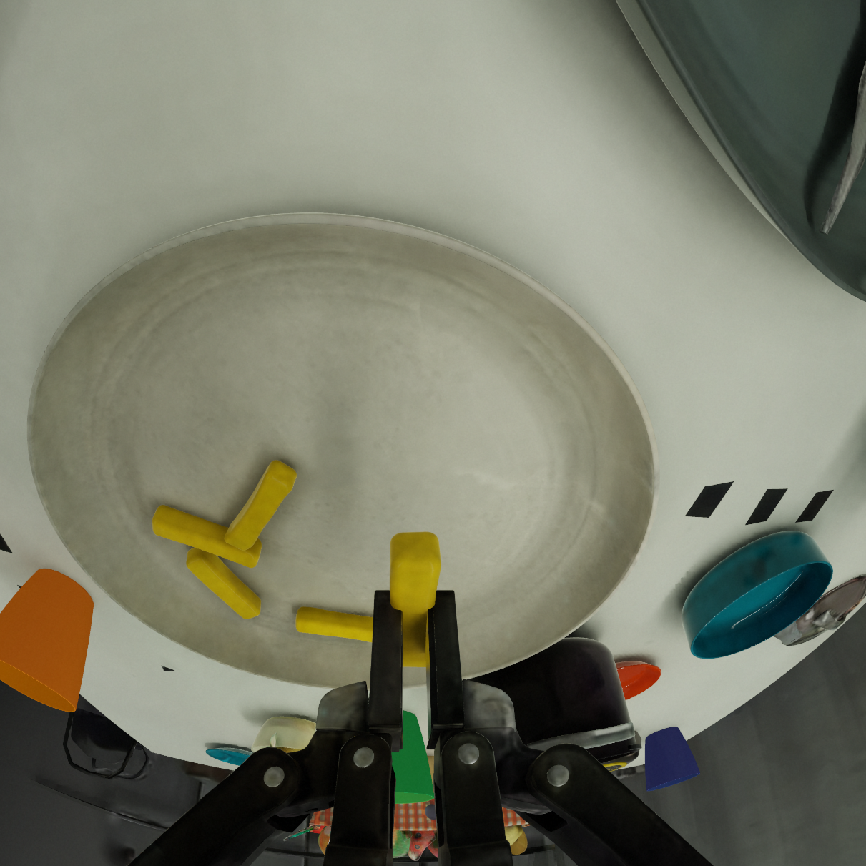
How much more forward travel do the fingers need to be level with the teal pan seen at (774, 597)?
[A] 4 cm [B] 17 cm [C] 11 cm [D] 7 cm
D
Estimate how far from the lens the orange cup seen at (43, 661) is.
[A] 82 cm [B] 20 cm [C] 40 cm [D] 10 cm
B
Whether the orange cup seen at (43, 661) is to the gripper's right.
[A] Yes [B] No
B
